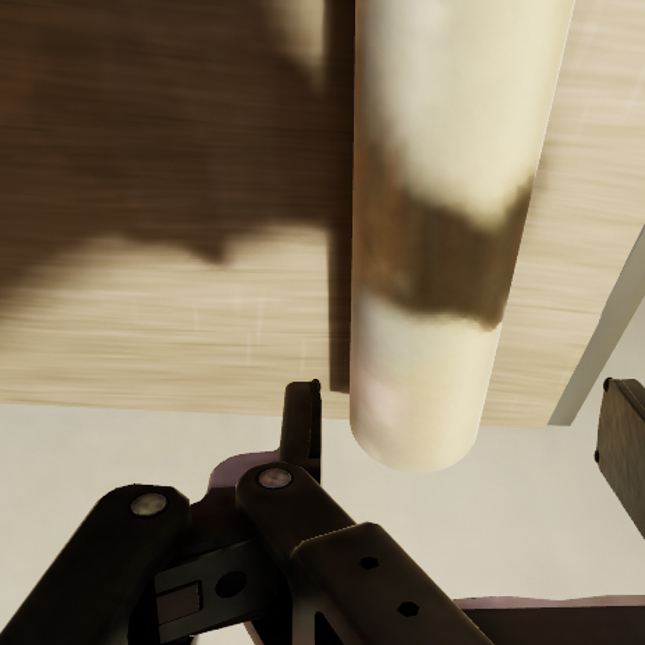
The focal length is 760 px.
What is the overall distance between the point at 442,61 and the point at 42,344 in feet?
0.61

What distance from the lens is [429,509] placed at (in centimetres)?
101.9

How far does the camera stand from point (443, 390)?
0.22 metres

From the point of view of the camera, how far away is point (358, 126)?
0.577 feet

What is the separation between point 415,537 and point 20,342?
0.79 meters

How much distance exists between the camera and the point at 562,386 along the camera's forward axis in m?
0.29

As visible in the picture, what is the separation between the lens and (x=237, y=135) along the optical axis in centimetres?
20.8

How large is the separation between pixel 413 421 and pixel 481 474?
2.931ft

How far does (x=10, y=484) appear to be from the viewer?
0.87 metres

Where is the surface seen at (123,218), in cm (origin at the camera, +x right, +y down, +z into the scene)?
(-6.0, -3.1, 23.0)

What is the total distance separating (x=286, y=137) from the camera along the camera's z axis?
208 millimetres

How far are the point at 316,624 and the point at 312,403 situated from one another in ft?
0.19

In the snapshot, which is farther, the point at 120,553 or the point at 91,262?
the point at 91,262

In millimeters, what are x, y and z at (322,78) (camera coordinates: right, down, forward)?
(0, -63, 195)

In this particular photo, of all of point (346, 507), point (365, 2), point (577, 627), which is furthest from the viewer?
point (346, 507)

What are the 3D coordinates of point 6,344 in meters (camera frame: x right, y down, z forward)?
(-0.111, 0.008, 0.274)

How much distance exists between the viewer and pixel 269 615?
121 mm

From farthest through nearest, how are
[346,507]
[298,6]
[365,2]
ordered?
[346,507]
[298,6]
[365,2]

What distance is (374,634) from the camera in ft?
0.27

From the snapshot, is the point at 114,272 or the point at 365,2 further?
the point at 114,272

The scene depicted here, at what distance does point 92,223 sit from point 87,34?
0.203ft

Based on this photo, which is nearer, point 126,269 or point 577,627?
point 577,627

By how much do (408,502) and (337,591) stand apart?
3.139ft
